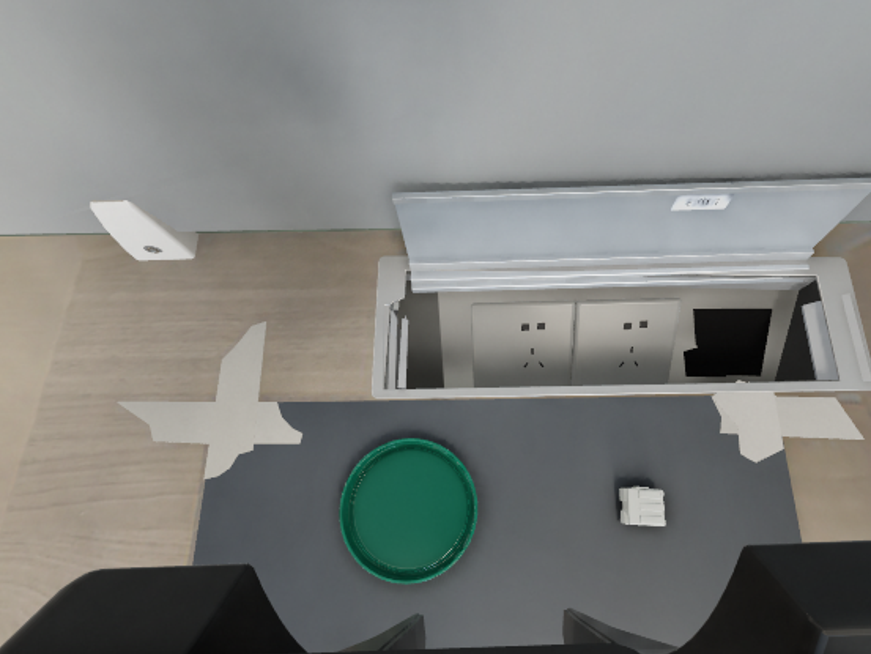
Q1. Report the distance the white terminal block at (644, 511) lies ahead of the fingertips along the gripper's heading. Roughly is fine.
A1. 13 cm

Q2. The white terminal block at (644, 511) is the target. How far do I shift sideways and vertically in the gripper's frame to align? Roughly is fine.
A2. Right 10 cm / down 6 cm

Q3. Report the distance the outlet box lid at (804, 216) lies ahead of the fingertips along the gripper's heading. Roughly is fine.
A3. 22 cm

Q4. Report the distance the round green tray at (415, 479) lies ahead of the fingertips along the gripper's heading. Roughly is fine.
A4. 15 cm

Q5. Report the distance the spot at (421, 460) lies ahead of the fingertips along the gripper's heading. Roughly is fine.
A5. 16 cm

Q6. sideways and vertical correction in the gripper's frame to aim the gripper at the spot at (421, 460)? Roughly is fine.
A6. Left 4 cm / down 4 cm

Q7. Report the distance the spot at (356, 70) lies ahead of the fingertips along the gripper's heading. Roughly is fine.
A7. 14 cm

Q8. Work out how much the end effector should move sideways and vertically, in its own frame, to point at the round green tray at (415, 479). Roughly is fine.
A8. Left 5 cm / down 5 cm

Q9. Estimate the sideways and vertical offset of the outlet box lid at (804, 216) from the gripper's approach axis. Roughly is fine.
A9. Right 22 cm / up 12 cm

